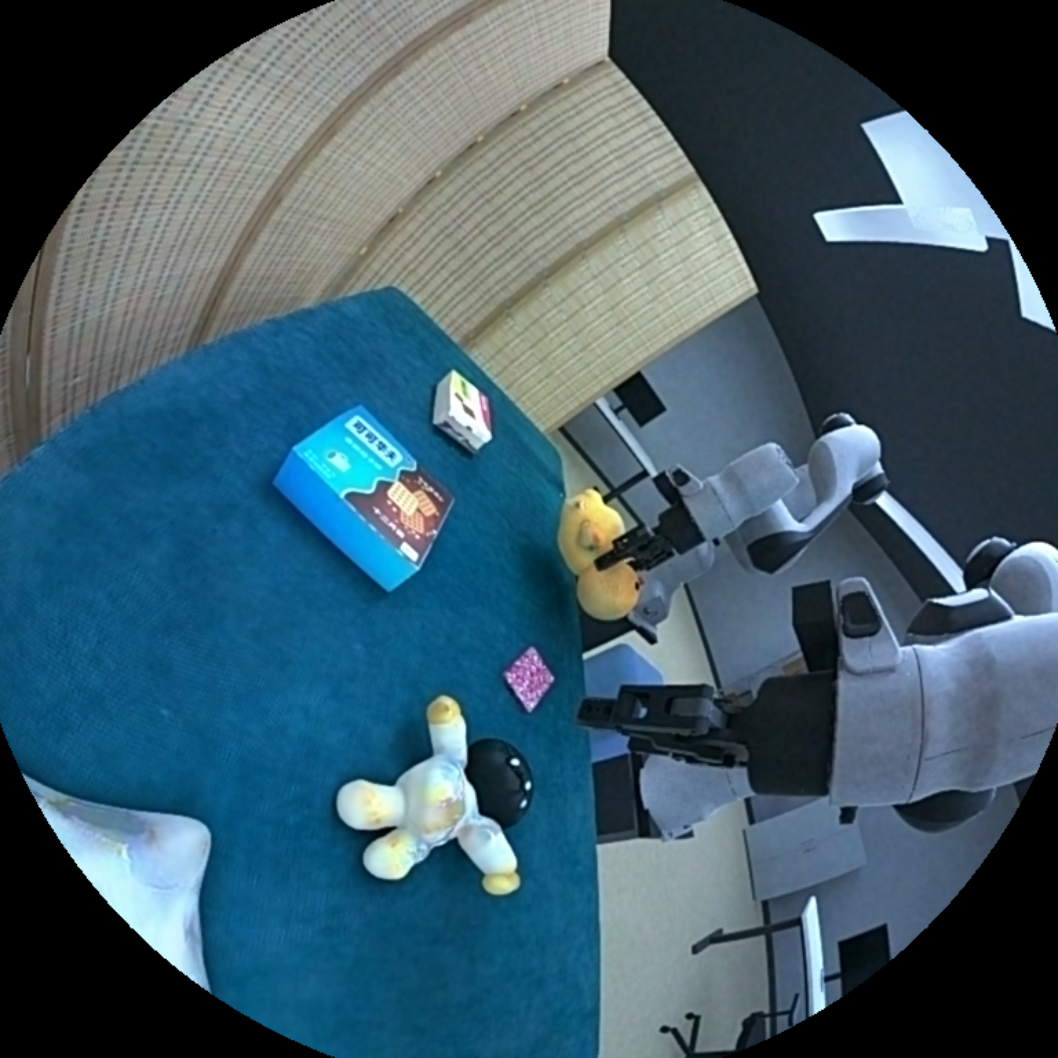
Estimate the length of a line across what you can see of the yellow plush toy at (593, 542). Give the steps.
True size: about 20.9 cm
Endpoints: (576, 496), (621, 617)
Size in the image = sqrt((621 - 576)^2 + (617 - 496)^2) = 129 px
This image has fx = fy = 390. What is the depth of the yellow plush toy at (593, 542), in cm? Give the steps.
Depth = focal length * true size / size in the image = 390 * 20.9 / 129 = 63.2 cm
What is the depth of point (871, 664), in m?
0.131
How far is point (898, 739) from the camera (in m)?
0.098
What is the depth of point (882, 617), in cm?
14.4
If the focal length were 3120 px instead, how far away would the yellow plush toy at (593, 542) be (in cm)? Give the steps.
Depth = focal length * true size / size in the image = 3120 * 20.9 / 129 = 505.5 cm
